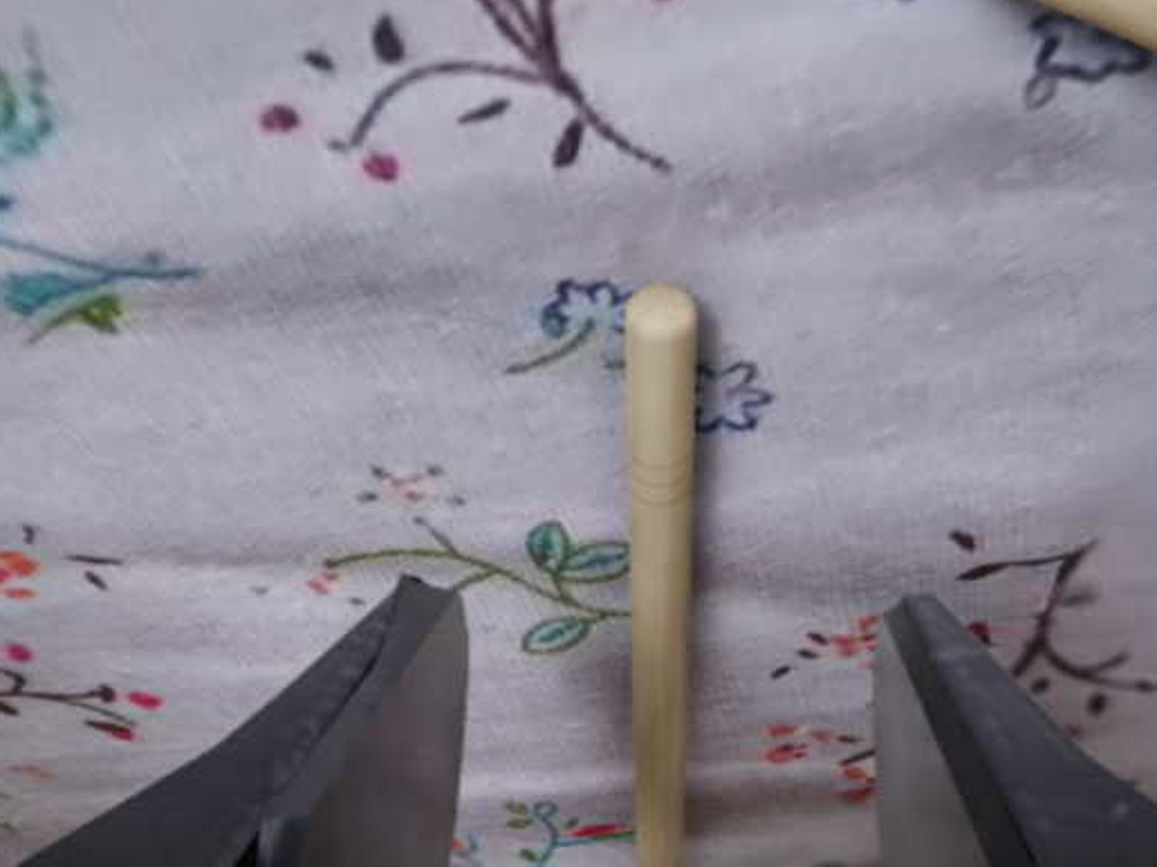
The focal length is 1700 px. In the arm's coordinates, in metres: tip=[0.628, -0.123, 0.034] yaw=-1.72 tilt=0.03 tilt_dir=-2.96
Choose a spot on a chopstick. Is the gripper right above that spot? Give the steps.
Chopstick: at (653, 653)
Spot straight below the gripper: (663, 480)
Gap right in the picture ~ -0.001 m
Gap up in the picture ~ -0.027 m
Picture right, in the arm's axes = (cos(yaw), sin(yaw)) = (cos(-1.72), sin(-1.72)) = (-0.149, -0.989)
Picture up, in the arm's axes = (-sin(yaw), cos(yaw)) = (0.989, -0.149)
Move = gap right * picture right + gap up * picture up = -0.001 * (-0.149, -0.989) + (-0.027) * (0.989, -0.149) = (-0.027, 0.005) m
New position = tip + move = (0.628, -0.123) + (-0.027, 0.005) = (0.601, -0.118) m
Distance to move = sqrt((-0.027)**2 + 0.005**2) = 0.027 m
Lined up (within 0.02 m)? 0.027 >= 0.02, so no
